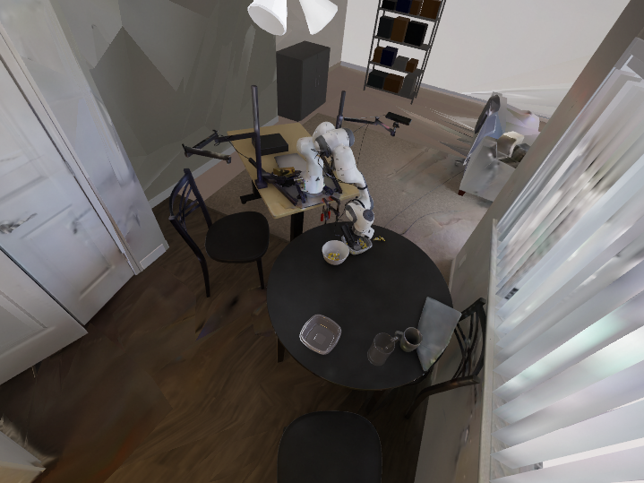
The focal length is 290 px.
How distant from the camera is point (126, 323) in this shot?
2.21m

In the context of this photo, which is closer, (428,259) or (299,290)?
(299,290)

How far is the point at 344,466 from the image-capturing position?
1369 mm

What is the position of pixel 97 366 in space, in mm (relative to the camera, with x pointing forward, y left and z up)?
(2008, 1427, -791)

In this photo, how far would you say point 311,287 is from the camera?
5.380ft

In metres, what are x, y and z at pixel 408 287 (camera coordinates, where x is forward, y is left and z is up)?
(1.691, -0.516, -0.264)

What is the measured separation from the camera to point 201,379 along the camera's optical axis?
1992 millimetres

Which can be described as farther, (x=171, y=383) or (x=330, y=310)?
(x=171, y=383)

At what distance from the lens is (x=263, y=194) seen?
203.4 cm

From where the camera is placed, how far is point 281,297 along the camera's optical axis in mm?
1586

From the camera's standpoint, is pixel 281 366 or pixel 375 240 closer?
pixel 375 240

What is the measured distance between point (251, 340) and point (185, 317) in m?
0.53

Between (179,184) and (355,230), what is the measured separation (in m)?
1.18

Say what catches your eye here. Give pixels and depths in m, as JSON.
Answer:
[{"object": "chair", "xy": [321, 451], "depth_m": 1.402}, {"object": "empty clear plastic container", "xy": [319, 337], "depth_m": 1.455}, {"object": "clear mug", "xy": [374, 356], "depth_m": 1.330}, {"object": "gray folded cloth", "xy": [445, 321], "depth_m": 1.543}]

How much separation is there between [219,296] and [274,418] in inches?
38.72

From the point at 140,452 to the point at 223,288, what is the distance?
1070 mm

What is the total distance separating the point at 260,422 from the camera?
1.85m

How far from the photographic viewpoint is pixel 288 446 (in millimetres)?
1410
